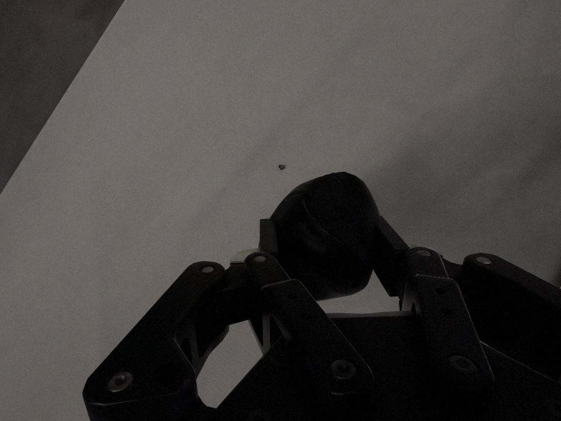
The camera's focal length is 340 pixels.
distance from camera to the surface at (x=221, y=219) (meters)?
0.265

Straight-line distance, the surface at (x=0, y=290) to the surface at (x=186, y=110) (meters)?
0.224

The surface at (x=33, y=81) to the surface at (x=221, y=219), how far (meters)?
1.074

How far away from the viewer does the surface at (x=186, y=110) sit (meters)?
0.234

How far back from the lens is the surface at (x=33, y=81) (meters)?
0.985

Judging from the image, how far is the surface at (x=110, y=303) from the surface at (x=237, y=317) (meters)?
0.217

